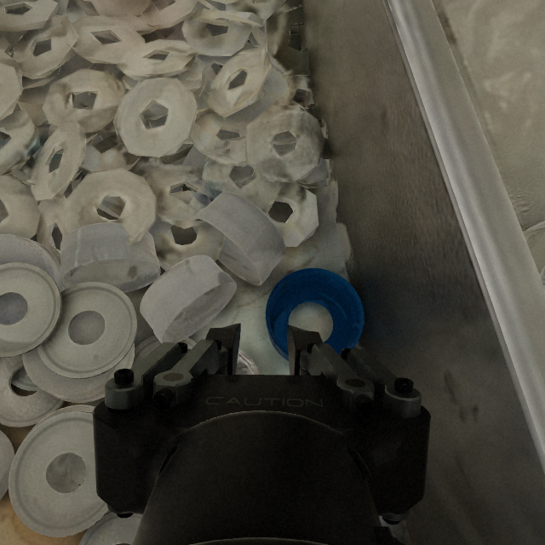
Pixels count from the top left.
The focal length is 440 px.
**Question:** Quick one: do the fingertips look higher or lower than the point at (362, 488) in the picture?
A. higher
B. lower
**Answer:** A

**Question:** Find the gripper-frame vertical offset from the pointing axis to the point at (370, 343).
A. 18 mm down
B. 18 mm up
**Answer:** A

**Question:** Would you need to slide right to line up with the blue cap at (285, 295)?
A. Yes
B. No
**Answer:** A

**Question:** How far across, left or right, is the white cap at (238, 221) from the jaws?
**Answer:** 14 mm left

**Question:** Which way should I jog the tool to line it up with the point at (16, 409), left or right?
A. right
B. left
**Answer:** B

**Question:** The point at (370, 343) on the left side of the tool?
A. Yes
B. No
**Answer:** B

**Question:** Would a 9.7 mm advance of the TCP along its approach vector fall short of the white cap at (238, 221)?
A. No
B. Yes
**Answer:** B

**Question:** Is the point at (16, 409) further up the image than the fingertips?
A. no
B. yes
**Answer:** A

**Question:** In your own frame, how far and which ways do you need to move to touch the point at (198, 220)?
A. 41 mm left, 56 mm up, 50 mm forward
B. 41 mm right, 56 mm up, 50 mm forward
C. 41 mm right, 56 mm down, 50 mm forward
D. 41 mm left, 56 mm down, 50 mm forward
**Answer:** A

